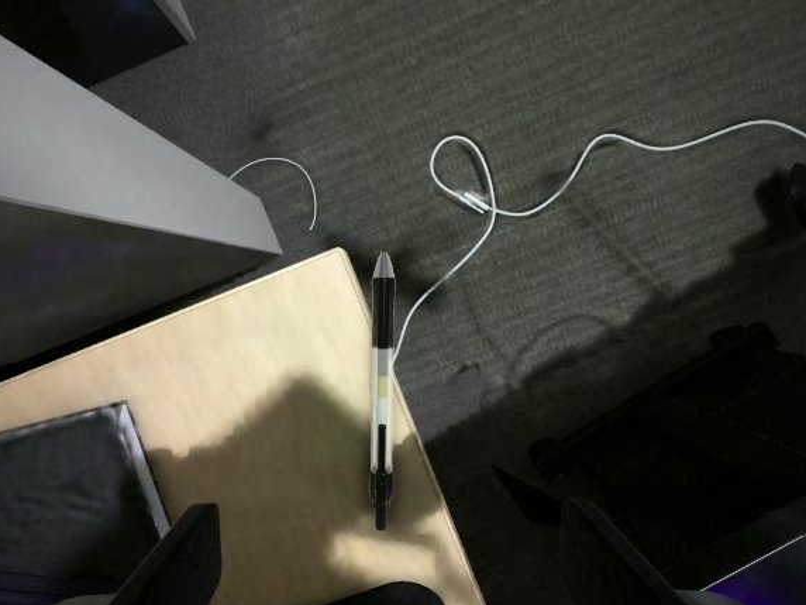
Q1. Where does the spot at pixel (66,179) sit laterally compared with the fingertips? In centimetres, please.
A1. Probably 23.2 centimeters left.

Q2. Relative to the gripper, how far over to the left or right is the spot at pixel (24,580)? In centimetres, please.
A2. Around 18.3 centimeters left.

Q3. What's the left-right separation from the fingertips to the spot at pixel (210,404)? In centimetres, please.
A3. That's 9.0 centimeters left.

Q4. Would you say the pen @ (383,384) is less than 6 centimeters from the gripper's fingertips? (yes/no)
A4. No.

